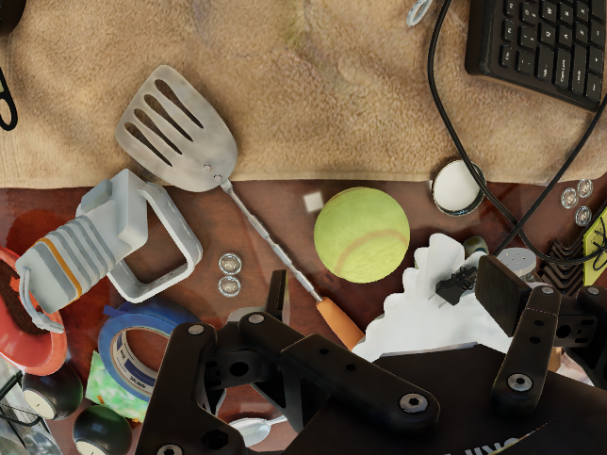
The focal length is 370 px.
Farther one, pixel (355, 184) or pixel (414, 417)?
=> Pixel (355, 184) sits farther back.
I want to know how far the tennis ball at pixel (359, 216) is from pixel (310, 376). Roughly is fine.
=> About 14 cm apart.
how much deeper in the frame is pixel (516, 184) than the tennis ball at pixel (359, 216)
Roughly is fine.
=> My estimate is 5 cm.
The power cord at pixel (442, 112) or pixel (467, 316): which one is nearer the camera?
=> The power cord at pixel (442, 112) is nearer the lens.
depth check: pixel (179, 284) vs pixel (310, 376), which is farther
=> It would be pixel (179, 284).
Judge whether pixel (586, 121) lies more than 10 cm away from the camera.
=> Yes
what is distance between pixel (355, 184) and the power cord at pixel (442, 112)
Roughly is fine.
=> 8 cm or so.
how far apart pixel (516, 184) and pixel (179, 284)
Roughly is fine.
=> My estimate is 29 cm.
